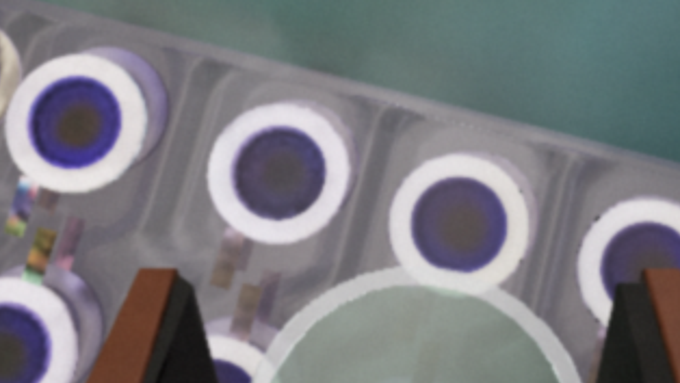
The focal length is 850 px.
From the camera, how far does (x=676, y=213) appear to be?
0.24 m

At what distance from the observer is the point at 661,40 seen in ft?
0.92

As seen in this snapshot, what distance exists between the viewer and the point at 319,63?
11.50 inches

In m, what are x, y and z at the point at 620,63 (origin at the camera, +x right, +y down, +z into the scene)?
(0.096, -0.044, 0.282)

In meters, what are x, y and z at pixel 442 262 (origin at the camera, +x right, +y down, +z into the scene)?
(0.030, 0.021, 0.248)

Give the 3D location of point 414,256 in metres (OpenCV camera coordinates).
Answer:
(0.022, 0.019, 0.249)

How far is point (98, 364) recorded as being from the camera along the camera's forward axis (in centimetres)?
8.8

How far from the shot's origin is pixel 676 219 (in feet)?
0.80

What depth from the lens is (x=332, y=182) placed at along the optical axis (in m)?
0.25

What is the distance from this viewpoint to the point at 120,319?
92mm

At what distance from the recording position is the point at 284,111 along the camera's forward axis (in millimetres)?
258

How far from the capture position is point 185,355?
0.09 meters
